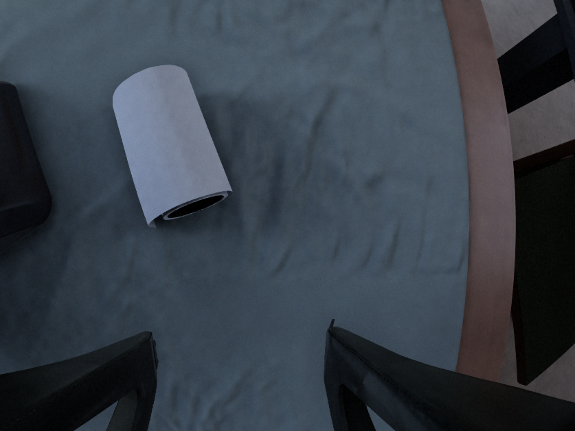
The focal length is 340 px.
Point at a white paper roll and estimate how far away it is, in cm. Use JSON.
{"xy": [165, 179], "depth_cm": 11.7}
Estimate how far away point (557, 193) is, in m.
0.408
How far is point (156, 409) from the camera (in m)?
0.136
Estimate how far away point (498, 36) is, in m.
0.778
